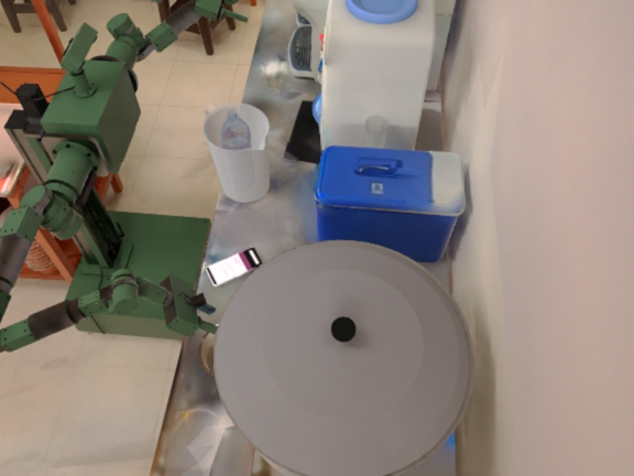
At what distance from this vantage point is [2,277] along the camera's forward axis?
1296 mm

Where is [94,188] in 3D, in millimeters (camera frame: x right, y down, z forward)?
(-831, -183, 2114)

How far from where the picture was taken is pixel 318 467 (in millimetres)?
1018

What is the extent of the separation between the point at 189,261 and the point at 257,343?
1358 millimetres

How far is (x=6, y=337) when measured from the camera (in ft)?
4.113

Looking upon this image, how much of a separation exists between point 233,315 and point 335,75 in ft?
2.752

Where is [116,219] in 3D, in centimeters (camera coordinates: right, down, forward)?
(-89.8, -8.1, 253.6)

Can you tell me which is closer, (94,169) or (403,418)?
(403,418)

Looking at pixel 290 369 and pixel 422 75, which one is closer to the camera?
pixel 290 369

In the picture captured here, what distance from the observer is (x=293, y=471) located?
3.368 ft

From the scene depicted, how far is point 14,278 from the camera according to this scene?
1323 mm

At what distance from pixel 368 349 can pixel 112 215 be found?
179.6 centimetres

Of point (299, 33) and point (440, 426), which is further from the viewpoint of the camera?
point (299, 33)

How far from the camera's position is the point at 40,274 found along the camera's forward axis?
2447 millimetres

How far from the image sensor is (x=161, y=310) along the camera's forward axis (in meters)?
2.281

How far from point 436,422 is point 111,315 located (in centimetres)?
160.1

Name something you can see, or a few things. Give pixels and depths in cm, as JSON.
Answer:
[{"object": "grey grid", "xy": [297, 32], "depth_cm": 221.9}, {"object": "translucent white pitcher", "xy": [251, 179], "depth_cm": 175.7}, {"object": "large metal pot", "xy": [446, 436], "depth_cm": 106.4}]

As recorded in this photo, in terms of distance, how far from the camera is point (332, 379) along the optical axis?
3.523 ft
